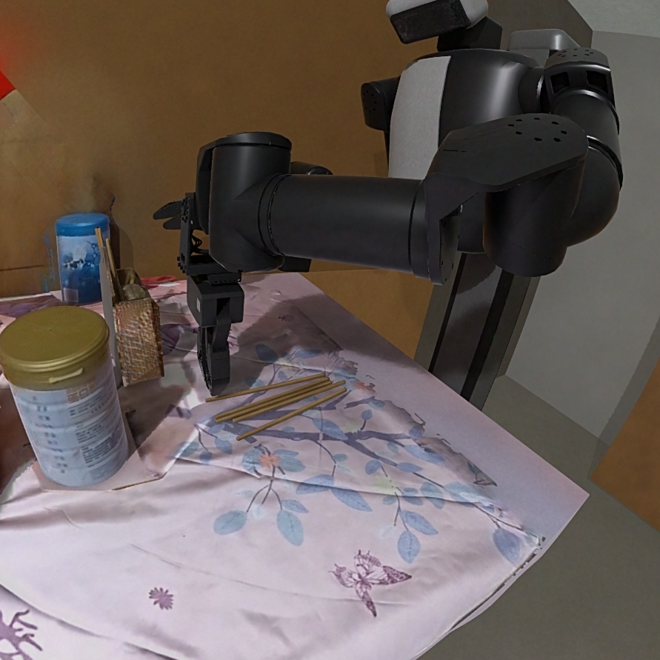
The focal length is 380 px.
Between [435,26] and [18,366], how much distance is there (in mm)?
686

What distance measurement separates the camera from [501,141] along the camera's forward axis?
208mm

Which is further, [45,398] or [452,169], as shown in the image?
[45,398]

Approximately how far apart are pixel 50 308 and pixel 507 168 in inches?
18.38

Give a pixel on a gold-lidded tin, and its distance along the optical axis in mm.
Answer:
(87, 432), 335 mm

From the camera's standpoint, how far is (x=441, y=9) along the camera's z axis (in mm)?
405

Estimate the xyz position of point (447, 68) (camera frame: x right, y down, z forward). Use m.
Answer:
(0.179, -0.403, 0.475)

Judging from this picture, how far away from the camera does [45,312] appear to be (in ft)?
1.155

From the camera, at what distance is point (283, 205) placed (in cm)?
29.4

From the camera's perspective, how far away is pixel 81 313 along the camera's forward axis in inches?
14.46

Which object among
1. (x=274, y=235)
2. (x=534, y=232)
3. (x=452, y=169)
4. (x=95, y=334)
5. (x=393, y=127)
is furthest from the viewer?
(x=393, y=127)

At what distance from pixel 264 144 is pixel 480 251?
1.399 ft

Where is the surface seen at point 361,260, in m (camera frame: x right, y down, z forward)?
(0.024, -0.054, 0.291)

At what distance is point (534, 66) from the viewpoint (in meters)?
0.409

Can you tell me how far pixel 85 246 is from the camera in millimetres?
656

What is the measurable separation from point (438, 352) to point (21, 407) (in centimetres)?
85.0

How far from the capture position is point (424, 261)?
258 millimetres

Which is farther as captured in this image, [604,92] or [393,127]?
[393,127]
